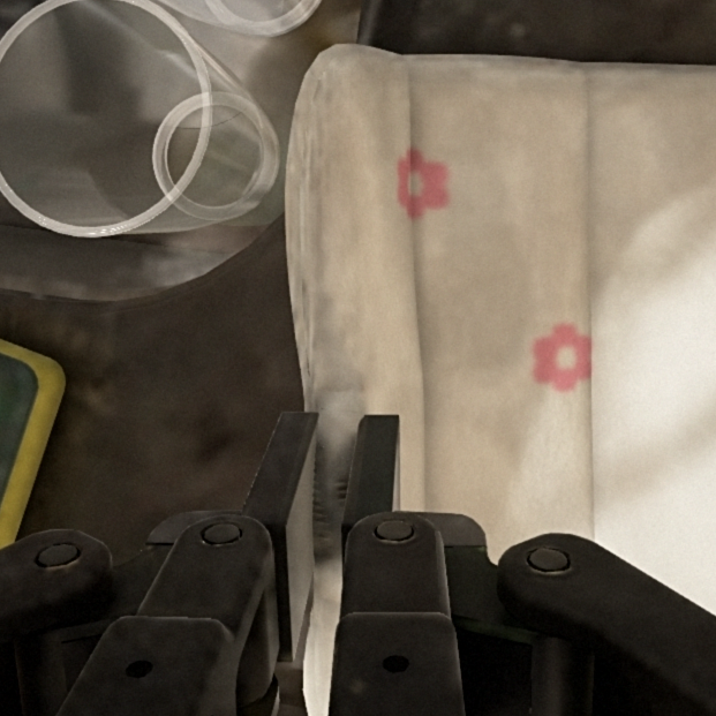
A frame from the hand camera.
**Which direction, up or down in its own view, must the hand go to point right at the glass located at (68, 97)? Use a full sentence.**
As shown by the wrist cam, the gripper reaches the glass located at (68, 97) in aim by moving up.

**How much further along its pointing direction must the tool tip go to reach the level of the glass located at (68, 97)? Use a full sentence.**
Only counting the approach direction, the glass located at (68, 97) is forward of the fingertip plane by 20.5 cm.

**Do I correct left or right to get aligned with the glass located at (68, 97)? Use a full sentence.**
Measured against the claw, the glass located at (68, 97) lies left.

